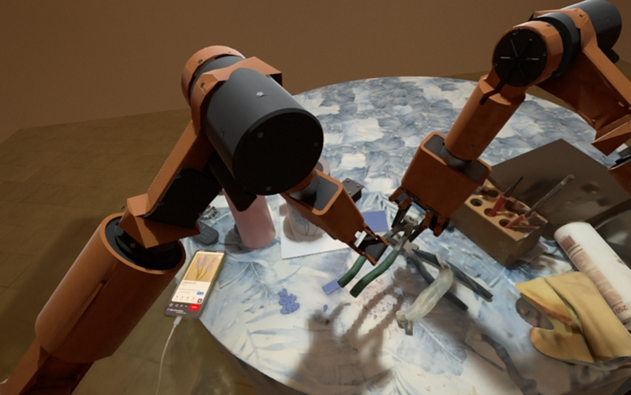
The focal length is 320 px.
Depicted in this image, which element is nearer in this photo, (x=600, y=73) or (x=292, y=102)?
(x=292, y=102)

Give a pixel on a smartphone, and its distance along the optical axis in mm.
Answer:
(185, 299), 635 mm

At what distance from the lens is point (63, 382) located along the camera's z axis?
0.251 meters

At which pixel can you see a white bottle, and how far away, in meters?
[583,238], 0.575 meters

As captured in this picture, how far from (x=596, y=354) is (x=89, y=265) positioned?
63.1 centimetres

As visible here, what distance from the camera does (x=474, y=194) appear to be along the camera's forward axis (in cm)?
65.8

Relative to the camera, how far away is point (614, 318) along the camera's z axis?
488mm

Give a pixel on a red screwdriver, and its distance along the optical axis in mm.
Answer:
(497, 207), 610 mm

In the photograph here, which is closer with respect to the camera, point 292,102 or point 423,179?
point 292,102

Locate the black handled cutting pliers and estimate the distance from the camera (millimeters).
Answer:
[410,253], 634 millimeters

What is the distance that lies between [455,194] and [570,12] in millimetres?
203

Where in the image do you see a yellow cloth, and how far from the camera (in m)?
(575, 320), 0.506 m

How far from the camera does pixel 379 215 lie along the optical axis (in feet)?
2.432

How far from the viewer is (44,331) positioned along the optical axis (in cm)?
21.3

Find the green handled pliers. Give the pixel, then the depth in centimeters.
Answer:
(408, 229), 53.7 centimeters

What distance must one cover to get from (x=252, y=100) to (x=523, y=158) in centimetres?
79.0

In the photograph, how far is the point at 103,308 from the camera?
0.671 feet

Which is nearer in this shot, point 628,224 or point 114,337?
point 114,337

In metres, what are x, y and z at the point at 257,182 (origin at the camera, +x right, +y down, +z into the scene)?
(-0.031, -0.008, 0.170)

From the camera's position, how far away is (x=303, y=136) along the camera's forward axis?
0.167m

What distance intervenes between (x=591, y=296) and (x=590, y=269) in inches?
2.16

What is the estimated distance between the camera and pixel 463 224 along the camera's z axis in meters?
0.666

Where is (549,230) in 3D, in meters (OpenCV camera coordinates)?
(0.459, 0.064, 0.628)
